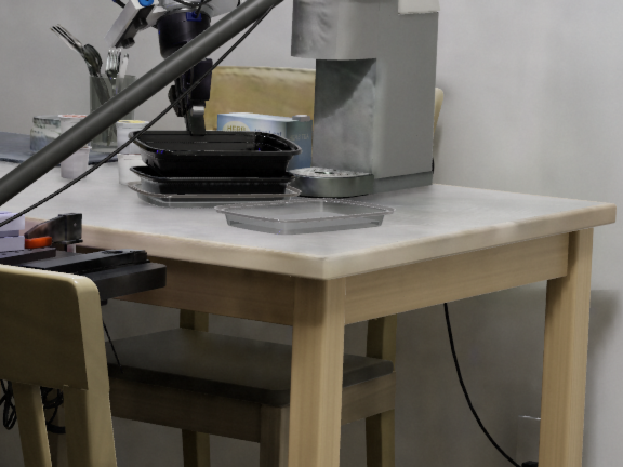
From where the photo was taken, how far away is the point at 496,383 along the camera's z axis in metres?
4.160

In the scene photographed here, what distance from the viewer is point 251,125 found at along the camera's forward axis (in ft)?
13.235

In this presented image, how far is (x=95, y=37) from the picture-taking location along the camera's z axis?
14.949ft

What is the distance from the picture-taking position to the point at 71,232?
335.0cm

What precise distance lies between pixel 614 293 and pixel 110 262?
1069 mm

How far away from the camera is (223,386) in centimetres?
384.0

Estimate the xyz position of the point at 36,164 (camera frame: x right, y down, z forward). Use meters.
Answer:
(-0.290, -0.072, 2.835)

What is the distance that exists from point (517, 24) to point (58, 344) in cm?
204.9

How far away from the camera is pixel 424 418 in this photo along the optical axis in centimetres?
424.4

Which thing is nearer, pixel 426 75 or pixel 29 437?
pixel 29 437

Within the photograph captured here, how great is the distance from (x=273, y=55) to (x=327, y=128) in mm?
540

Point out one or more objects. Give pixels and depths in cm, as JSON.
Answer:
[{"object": "clear lid", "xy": [319, 217], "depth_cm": 339.0}, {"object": "chair", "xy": [49, 347], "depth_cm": 214.4}]

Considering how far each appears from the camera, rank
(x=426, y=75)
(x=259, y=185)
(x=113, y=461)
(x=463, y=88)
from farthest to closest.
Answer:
(x=463, y=88)
(x=426, y=75)
(x=259, y=185)
(x=113, y=461)

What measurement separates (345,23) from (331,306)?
57.5 cm

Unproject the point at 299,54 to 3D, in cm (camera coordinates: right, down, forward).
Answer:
(-1.7, -24.8, 372.8)

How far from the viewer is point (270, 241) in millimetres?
3330

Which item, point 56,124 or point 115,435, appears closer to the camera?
point 56,124

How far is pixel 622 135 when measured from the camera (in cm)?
399.4
